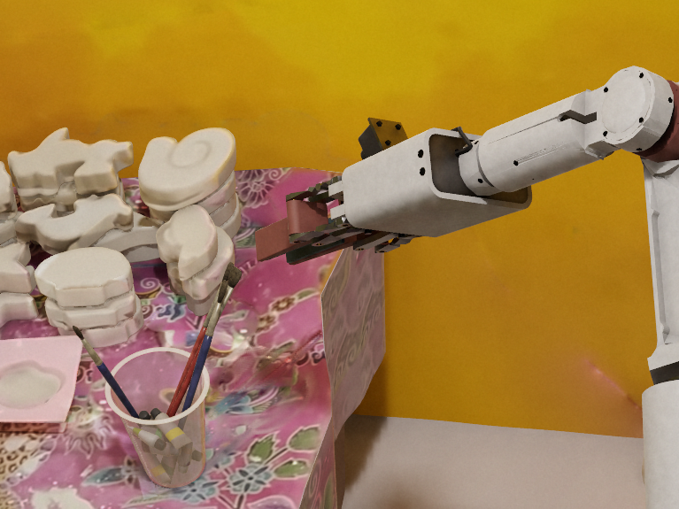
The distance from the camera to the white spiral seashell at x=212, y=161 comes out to 1.6 m.
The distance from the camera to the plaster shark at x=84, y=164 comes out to 1.6 m.
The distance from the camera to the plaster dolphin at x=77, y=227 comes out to 1.6 m.
